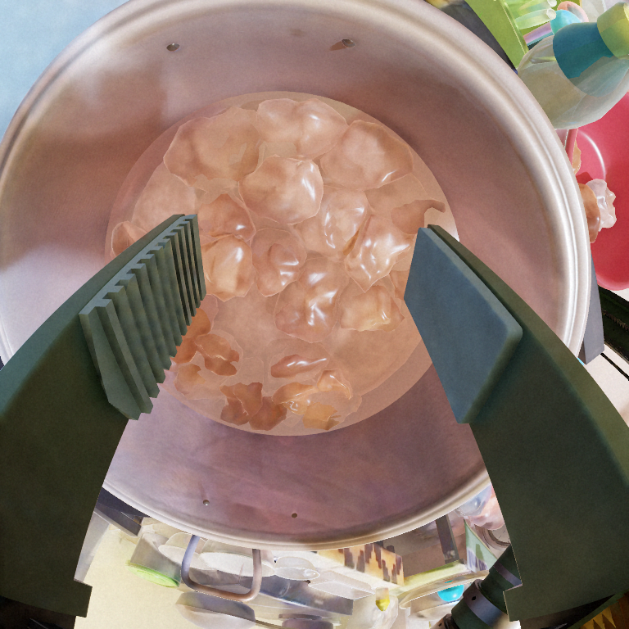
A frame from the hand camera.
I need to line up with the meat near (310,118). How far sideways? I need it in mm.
right by 2 mm
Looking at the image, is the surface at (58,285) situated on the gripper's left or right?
left
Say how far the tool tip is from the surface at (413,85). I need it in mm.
82 mm
